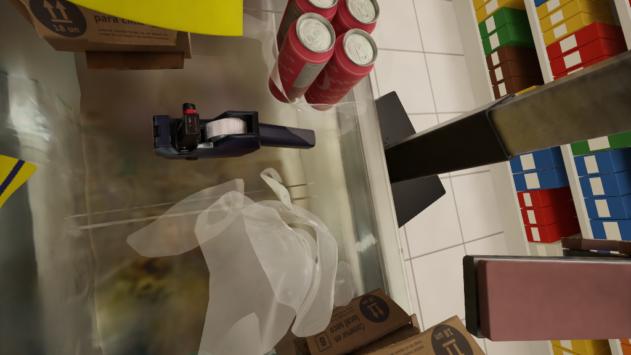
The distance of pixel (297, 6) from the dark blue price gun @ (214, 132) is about 0.201 m.
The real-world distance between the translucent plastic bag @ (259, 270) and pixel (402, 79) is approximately 1.710 m.
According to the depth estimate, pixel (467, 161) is 0.737 m from the camera.
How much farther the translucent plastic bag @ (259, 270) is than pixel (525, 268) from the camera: 0.296 m.
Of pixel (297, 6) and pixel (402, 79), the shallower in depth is pixel (297, 6).
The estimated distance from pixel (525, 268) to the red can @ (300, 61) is 0.340 m.
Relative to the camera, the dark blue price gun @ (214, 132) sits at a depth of 0.346 m.
